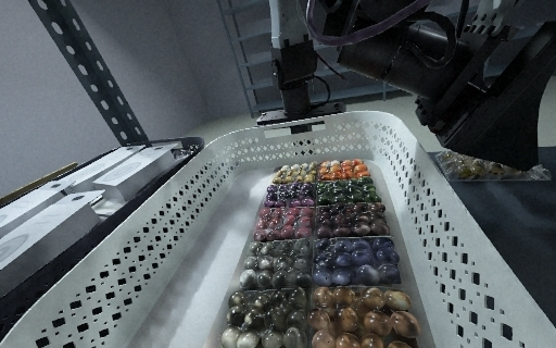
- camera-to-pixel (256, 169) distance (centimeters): 36.7
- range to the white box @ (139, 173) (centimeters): 30.0
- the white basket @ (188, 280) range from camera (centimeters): 20.9
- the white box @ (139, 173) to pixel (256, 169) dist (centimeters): 17.0
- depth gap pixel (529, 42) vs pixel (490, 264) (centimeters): 5.7
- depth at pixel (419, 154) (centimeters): 19.0
